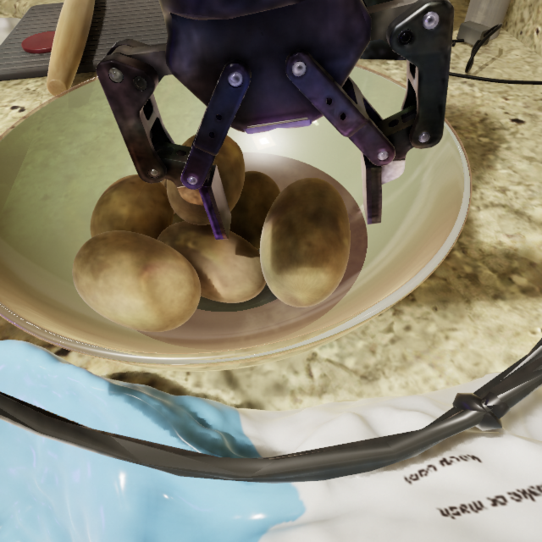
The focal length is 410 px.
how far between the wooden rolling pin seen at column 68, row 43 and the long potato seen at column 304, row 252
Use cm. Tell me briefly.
49.4 centimeters or so.
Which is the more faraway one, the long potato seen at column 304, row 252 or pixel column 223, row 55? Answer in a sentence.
It's the long potato seen at column 304, row 252.
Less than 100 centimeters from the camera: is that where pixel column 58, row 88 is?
Yes.
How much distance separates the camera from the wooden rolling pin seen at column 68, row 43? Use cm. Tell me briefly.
Depth: 52.1 centimeters.
